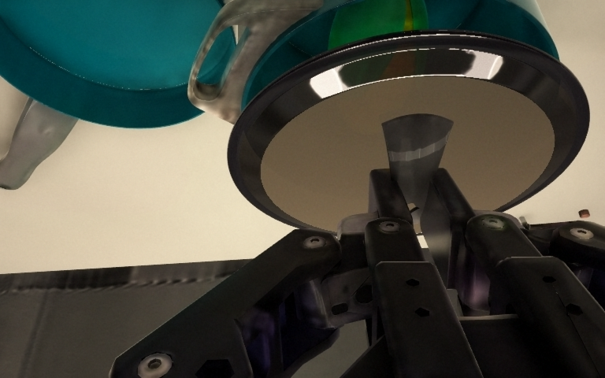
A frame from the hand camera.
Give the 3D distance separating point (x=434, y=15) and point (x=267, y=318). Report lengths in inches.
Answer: about 7.8 in
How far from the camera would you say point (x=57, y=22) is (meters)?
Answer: about 0.256 m
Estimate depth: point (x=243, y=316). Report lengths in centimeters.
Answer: about 9.9 cm
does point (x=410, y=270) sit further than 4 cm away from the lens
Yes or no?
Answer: yes
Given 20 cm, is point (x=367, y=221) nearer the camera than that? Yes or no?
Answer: yes
